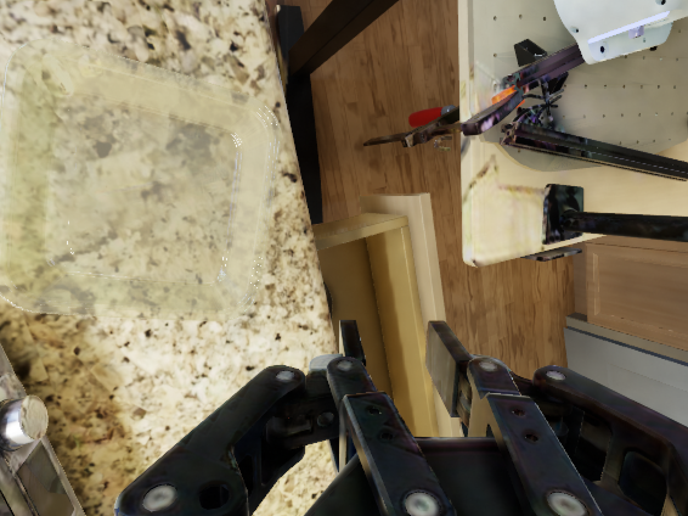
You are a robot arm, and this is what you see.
Input: ok so the surface at column 240, row 327 and the translucent container seen at column 105, row 142, which one is further away from the camera in this shot
Output: surface at column 240, row 327
Input: Could you work out the distance between the surface at column 286, row 410 and the translucent container seen at column 105, row 142 (meters)? Number only.
Output: 0.273
Input: Is distance camera to the surface at column 266, row 253 smaller than 0.6 metres?
Output: Yes.
Input: Range to the surface at column 475, row 274 (meters)? Number only.
Output: 1.695
Input: Pick the nearer of the surface at column 114, row 403 and the surface at column 254, row 506.
Output: surface at column 254, row 506
Input: Need the closer of the surface at column 286, row 410 and the surface at column 268, row 303 to the camera.
Output: surface at column 286, row 410
Input: how far is it the surface at column 475, row 274 to the surface at column 240, row 327
Answer in meters. Number only.
Output: 1.488
